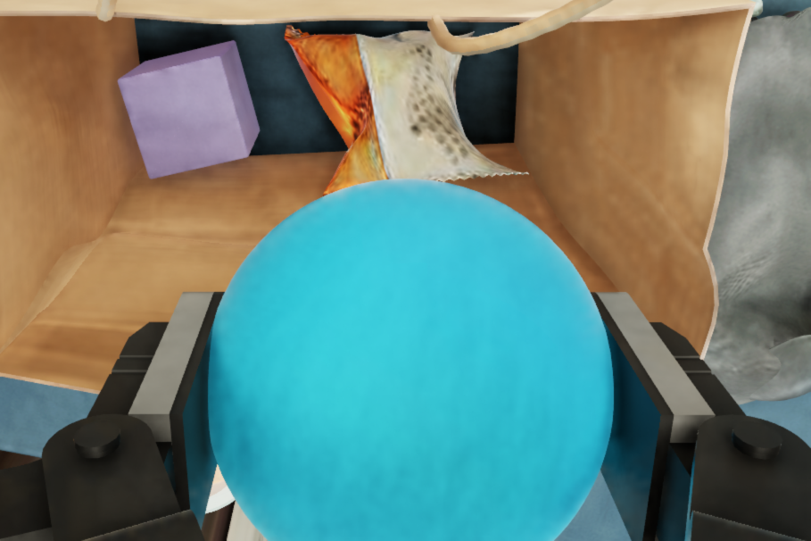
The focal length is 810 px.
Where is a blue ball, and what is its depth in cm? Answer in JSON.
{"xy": [448, 309], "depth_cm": 10.1}
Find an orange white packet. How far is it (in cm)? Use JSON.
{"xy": [368, 107], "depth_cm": 37.6}
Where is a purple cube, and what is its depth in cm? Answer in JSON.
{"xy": [197, 90], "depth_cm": 37.6}
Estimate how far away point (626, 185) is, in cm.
26.6
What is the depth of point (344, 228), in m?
0.111
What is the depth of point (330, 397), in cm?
9.9
